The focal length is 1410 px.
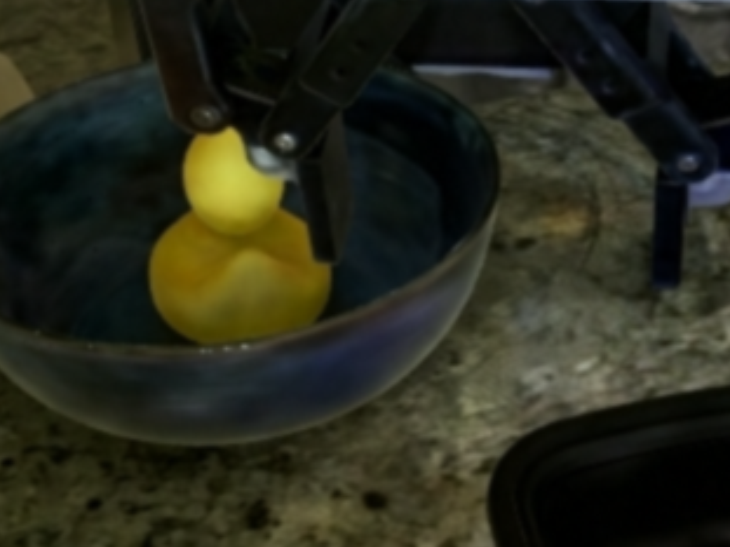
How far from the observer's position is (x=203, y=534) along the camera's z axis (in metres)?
0.432

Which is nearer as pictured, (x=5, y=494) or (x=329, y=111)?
(x=329, y=111)

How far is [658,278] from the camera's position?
1.085 feet

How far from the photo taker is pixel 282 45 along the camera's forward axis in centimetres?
67.6

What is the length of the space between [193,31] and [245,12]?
0.381m

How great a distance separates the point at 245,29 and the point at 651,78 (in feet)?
0.317

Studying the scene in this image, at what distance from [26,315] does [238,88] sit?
0.687 ft

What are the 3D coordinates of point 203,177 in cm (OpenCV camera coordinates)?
(-5.3, -3.2, 47.1)

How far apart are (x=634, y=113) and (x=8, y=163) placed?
289 millimetres

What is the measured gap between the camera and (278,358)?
40.7cm

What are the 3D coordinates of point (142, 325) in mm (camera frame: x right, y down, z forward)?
(-78, 18, 502)

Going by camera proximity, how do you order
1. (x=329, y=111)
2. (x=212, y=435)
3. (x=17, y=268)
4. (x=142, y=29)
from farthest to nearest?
(x=142, y=29), (x=17, y=268), (x=212, y=435), (x=329, y=111)

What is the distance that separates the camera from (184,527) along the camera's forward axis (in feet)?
1.428

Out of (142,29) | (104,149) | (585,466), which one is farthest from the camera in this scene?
(142,29)

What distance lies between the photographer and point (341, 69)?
11.67 inches

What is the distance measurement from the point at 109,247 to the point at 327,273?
96 millimetres

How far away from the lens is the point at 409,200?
535 mm

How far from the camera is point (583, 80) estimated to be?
28.3 centimetres

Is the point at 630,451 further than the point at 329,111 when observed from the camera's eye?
Yes

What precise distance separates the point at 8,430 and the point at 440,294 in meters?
0.154

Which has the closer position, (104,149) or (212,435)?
(212,435)

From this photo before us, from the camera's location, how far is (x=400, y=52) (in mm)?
295

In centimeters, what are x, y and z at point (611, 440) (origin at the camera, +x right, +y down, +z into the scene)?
(7.1, 4.8, 40.2)
